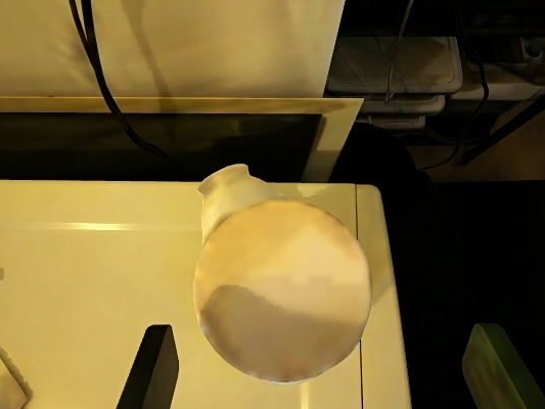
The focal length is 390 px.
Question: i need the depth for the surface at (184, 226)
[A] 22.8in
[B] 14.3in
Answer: [B] 14.3in

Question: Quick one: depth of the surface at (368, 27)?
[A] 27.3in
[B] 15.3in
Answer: [A] 27.3in

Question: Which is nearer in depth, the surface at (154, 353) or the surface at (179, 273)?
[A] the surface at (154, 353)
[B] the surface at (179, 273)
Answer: [A] the surface at (154, 353)

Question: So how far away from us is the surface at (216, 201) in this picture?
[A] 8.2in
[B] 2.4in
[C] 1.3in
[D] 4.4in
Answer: [A] 8.2in

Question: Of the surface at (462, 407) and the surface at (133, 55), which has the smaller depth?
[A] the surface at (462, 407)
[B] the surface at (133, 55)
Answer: [B] the surface at (133, 55)

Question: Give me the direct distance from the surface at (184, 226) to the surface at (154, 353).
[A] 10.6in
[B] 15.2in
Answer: [A] 10.6in

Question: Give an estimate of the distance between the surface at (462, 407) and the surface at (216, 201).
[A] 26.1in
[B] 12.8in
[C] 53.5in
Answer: [C] 53.5in

